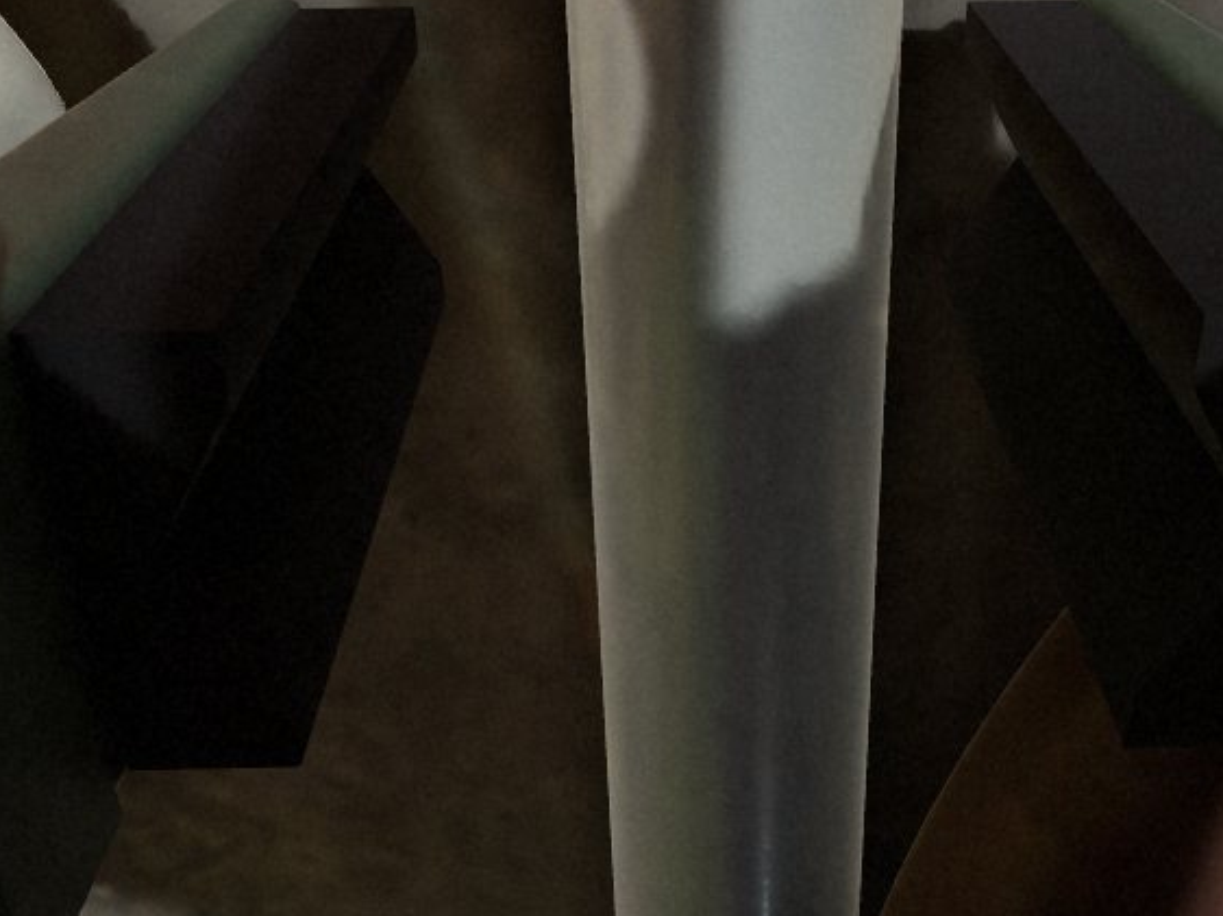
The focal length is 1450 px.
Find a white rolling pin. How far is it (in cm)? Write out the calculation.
Location: (760, 486)
Endpoints: (590, 459), (881, 459)
Size in pixels = 881 - 590 = 291 px
Real size ~ 2.6 cm
Distance from the camera = focal length * real size / size in pixels = 1450 * 2.6 / 291 = 13.0 cm
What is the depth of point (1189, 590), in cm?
6.3
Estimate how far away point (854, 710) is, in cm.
13.8
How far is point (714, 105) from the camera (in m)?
0.106
